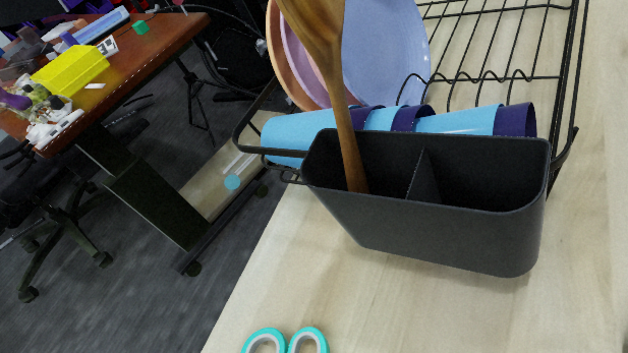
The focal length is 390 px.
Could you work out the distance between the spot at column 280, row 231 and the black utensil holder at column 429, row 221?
21.8 centimetres
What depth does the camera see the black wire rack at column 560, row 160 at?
23.0 centimetres
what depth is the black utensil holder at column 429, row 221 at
22.7 centimetres
